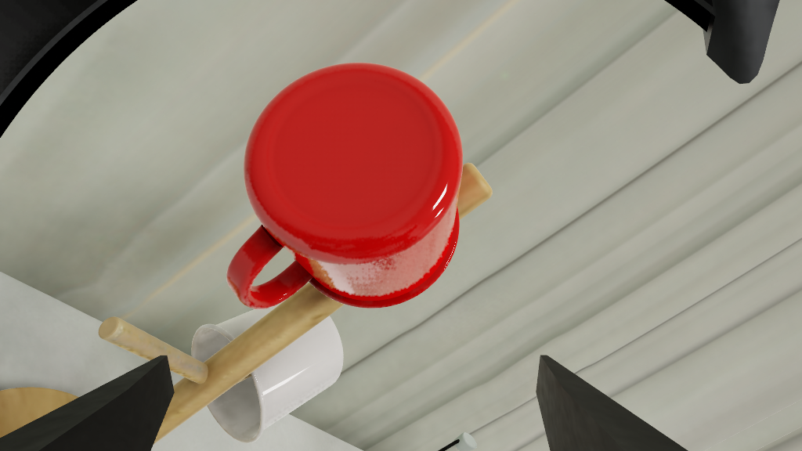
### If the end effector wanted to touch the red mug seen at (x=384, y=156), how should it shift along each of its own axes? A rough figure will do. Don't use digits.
right one centimetre; up four centimetres; forward five centimetres

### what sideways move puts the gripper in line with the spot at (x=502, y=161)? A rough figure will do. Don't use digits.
right nine centimetres

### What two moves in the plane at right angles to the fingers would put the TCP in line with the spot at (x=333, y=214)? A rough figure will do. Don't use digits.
left one centimetre; up three centimetres

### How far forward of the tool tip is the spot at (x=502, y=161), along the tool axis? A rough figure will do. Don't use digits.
twenty-nine centimetres

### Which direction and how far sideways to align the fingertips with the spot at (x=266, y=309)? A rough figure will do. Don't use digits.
left seven centimetres

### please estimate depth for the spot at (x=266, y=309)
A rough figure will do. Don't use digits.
twenty-nine centimetres

